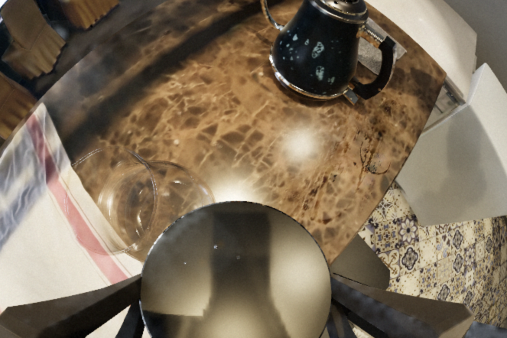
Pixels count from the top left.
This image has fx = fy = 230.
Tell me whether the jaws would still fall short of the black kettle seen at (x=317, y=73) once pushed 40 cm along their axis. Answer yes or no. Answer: No.
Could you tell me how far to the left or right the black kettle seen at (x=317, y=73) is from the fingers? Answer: 12.5 cm right.
